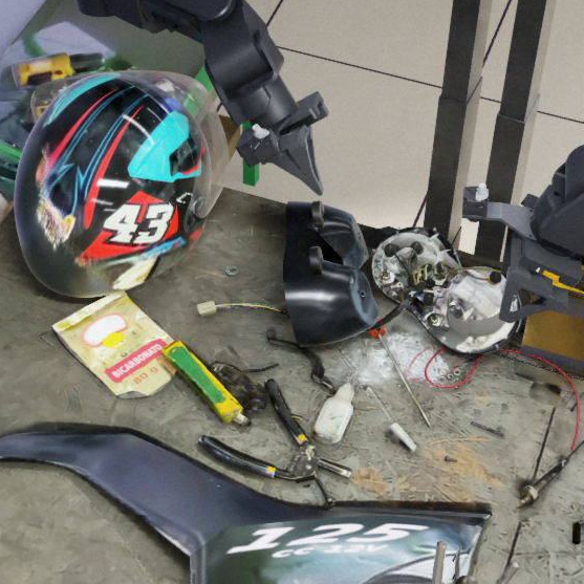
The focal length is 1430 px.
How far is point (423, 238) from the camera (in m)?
1.813
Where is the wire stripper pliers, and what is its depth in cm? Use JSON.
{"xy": [311, 460], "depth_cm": 165.1}
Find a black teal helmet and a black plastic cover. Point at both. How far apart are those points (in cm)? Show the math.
Black teal helmet: pixel (144, 155), depth ≈ 171.3 cm
Black plastic cover: pixel (327, 305), depth ≈ 169.5 cm
Gap across the image ≈ 28.2 cm
Depth gap = 171.3 − 169.5 = 1.8 cm
Distance = √(gap across the image² + depth gap²) = √(28.2² + 1.8²) = 28.3 cm
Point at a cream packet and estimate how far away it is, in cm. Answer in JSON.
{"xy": [107, 349], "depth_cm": 176.8}
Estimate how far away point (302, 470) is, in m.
1.642
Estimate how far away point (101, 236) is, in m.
1.704
